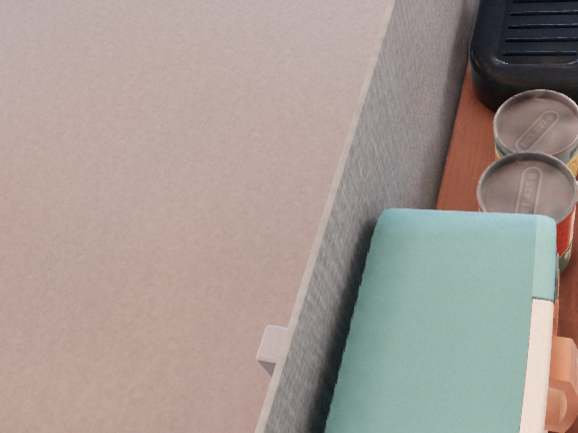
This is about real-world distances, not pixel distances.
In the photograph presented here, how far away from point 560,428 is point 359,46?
1410 mm

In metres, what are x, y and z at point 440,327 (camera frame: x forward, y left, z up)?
(0.361, -0.078, -0.057)

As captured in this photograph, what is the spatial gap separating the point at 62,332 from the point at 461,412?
4.289 feet

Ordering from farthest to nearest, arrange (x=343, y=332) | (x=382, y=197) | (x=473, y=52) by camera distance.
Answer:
(x=473, y=52)
(x=382, y=197)
(x=343, y=332)

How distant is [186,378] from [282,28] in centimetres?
94.2

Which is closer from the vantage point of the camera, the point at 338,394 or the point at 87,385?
the point at 338,394

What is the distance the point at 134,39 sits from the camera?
1.975m

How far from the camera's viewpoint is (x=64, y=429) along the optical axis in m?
1.384

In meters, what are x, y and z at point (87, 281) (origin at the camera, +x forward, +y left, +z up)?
(1.564, 0.437, -0.141)

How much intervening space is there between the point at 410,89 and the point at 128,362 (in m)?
1.086

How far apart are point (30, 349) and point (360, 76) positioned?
95.0 centimetres

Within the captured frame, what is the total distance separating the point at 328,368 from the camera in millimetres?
383

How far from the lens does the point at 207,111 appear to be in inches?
68.73

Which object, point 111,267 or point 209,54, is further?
point 209,54

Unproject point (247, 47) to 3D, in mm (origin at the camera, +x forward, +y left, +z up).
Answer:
(1833, 107, 437)

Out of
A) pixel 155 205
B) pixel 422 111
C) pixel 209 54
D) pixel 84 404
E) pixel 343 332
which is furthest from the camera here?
pixel 209 54

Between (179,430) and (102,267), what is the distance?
0.435 metres

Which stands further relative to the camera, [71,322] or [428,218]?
[71,322]

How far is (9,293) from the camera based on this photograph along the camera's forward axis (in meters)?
1.606

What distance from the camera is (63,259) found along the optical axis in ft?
5.304

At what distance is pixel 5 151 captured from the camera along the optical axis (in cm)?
186.7

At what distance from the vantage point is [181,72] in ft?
6.067

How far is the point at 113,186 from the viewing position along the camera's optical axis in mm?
1695
